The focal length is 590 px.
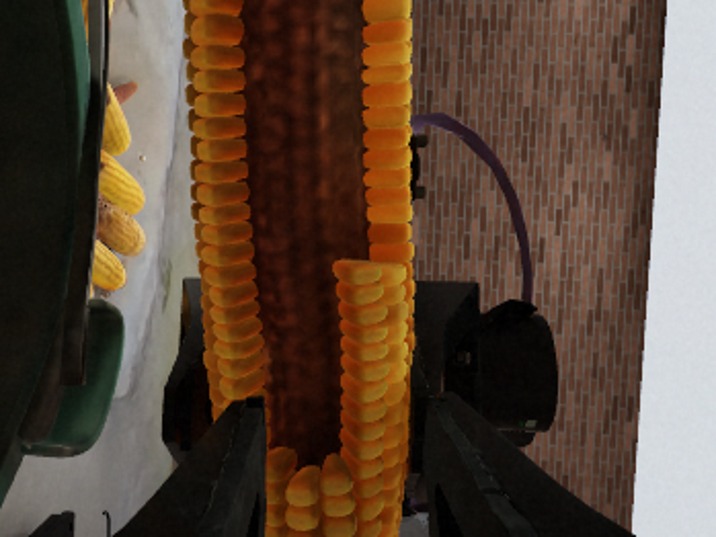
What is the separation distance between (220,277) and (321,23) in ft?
0.17

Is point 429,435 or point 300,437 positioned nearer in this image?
point 429,435

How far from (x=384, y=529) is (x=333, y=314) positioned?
1.91 inches

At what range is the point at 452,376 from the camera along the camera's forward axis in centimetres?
18.0

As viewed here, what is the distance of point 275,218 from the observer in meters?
0.12

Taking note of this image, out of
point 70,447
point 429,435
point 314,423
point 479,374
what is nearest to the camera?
point 429,435

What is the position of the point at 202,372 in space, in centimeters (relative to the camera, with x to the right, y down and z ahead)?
(-3.5, 2.3, 13.0)

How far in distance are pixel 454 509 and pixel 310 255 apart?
0.183ft

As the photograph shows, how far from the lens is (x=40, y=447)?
0.21 m

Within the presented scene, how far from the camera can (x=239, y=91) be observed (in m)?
0.12

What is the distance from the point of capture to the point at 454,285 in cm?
18.8

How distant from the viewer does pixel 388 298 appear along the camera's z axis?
0.12 metres

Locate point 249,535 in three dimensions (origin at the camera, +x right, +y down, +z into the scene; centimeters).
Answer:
(-1.6, 3.8, 8.5)

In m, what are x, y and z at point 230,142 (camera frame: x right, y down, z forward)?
(-0.025, -0.025, 0.112)

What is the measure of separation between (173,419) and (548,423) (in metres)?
0.21

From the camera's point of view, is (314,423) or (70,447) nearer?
(314,423)

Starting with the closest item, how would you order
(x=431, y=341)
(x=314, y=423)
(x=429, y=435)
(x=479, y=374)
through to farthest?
(x=429, y=435) → (x=314, y=423) → (x=431, y=341) → (x=479, y=374)

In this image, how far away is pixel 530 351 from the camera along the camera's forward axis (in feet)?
0.90

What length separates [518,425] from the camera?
11.08 inches

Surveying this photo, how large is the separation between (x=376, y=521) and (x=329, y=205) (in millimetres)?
66

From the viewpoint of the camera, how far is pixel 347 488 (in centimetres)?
11.7

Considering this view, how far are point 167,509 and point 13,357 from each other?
0.612 ft

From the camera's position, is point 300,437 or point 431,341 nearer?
point 300,437
